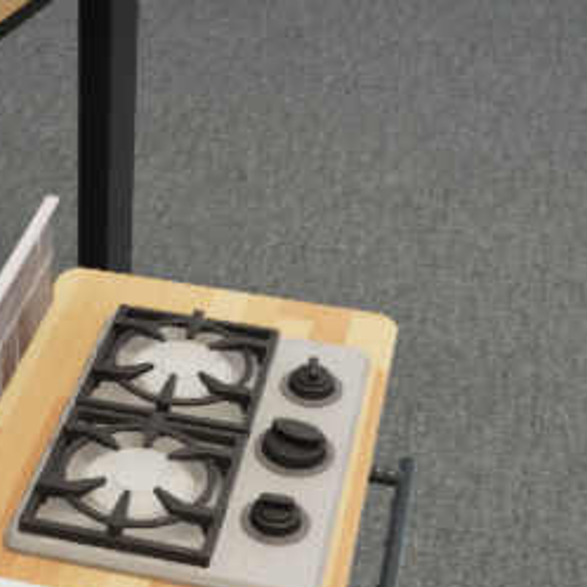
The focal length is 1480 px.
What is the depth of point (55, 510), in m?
1.022
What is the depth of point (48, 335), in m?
1.205
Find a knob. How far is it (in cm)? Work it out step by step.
Position in the image: (288, 444)
Edge pixels: (261, 443), (327, 443)
Size in the image = 327 - 261 = 66 px
Actual size: about 4.7 cm
Depth = focal length * actual size / size in the image = 1480 * 4.7 / 66 = 105.4 cm
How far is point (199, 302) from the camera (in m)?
1.245
